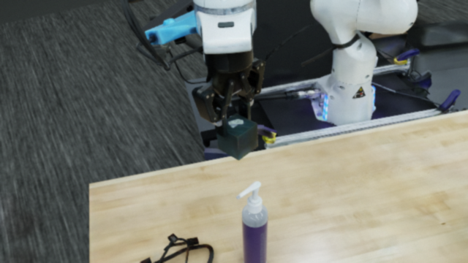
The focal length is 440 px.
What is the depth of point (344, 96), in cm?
120.6
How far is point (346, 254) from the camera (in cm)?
88.2
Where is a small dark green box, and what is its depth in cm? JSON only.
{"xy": [240, 144], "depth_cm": 72.7}
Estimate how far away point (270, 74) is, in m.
1.516
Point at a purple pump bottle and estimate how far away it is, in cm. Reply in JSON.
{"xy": [259, 221], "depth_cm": 76.5}
